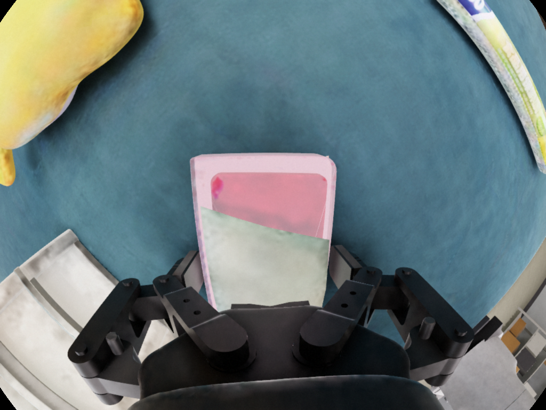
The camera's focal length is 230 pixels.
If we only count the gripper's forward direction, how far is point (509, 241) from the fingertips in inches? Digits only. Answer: 0.4
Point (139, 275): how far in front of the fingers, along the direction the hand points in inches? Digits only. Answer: 0.3
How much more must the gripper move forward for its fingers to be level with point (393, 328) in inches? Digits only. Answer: 0.7
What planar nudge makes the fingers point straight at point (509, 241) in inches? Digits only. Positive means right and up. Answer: (+12.6, -0.7)
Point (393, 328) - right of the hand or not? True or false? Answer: true
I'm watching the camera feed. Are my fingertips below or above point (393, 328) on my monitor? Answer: above
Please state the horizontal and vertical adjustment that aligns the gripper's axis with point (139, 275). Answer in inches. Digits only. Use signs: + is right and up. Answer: (-4.1, -0.9)
